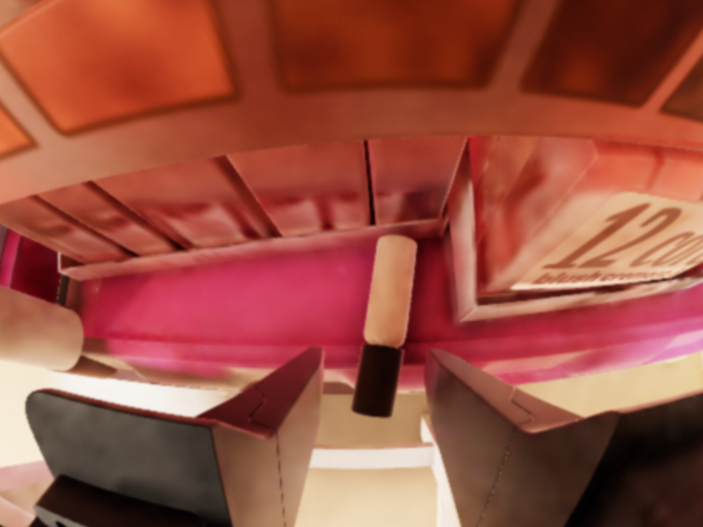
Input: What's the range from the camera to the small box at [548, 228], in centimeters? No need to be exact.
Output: 7
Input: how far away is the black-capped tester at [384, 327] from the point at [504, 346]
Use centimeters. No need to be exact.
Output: 5
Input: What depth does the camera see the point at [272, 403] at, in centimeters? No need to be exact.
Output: 6
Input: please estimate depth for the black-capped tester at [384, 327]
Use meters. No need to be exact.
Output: 0.12
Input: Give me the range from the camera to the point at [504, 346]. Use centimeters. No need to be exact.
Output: 13
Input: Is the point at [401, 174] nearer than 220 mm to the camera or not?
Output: yes
